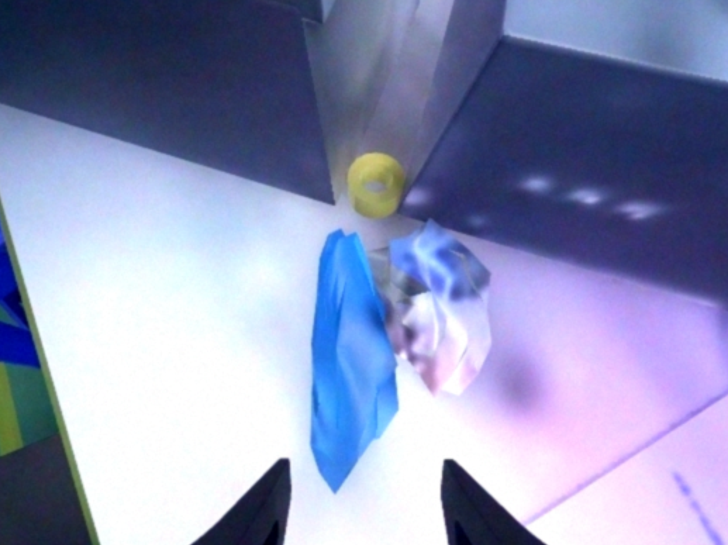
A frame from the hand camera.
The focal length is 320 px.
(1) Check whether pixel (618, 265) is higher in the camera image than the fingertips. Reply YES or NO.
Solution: YES
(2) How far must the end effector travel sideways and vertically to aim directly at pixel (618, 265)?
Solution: 0.101 metres to the right / 0.054 metres up
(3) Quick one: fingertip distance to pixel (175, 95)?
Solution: 0.134 metres
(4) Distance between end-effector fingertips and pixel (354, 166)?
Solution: 0.114 metres
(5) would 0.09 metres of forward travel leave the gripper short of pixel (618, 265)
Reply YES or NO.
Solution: NO
